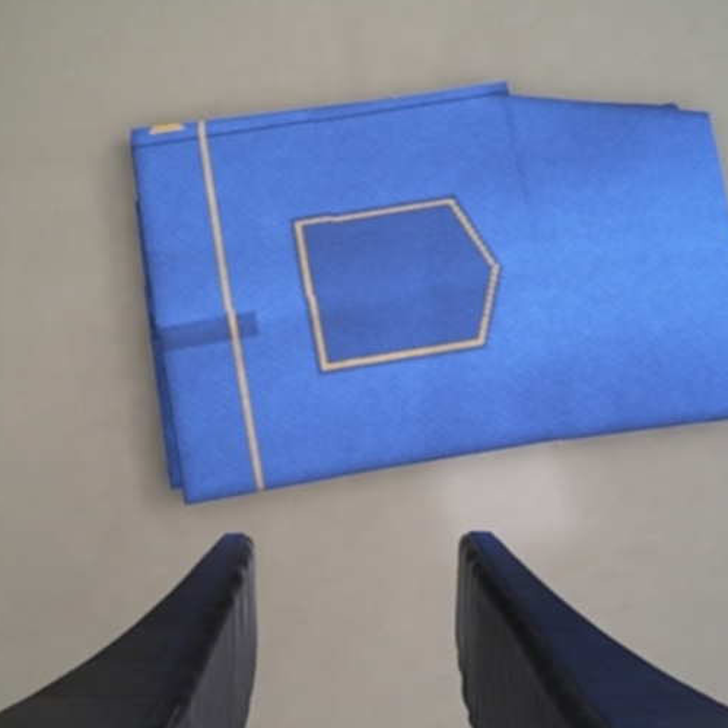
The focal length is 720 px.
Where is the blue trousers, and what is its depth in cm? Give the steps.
Location: (511, 298)
Edges: (417, 95), (472, 453)
Apparent span = √((472 − 417)² + (453 − 95)²) = 362 px
Physical span ≈ 15.2 cm
Distance = focal length × physical span ÷ apparent span = 720 × 15.2 ÷ 362 = 30.2 cm
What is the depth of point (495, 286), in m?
0.295
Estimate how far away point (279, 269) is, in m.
0.295
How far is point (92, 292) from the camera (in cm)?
31.1
